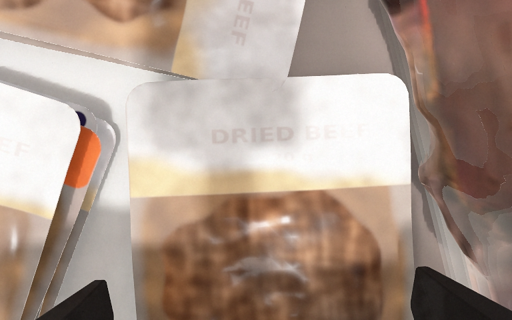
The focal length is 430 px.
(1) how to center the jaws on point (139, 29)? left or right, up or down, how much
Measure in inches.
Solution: It needs 1.3 inches to the left and 2.5 inches up.
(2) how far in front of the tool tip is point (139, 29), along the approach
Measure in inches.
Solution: Estimated 1.3 inches.
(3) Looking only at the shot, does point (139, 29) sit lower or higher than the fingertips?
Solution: In the shot, point (139, 29) appears higher than the fingertips.
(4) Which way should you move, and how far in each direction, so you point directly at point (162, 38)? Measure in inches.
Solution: About 1.1 inches to the left and 2.4 inches up.
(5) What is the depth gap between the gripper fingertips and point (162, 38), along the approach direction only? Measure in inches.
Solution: About 1.3 inches along the axis.
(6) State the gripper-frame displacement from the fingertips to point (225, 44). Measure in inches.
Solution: Looks like 0.4 inches to the left, 2.3 inches up and 1.3 inches forward.
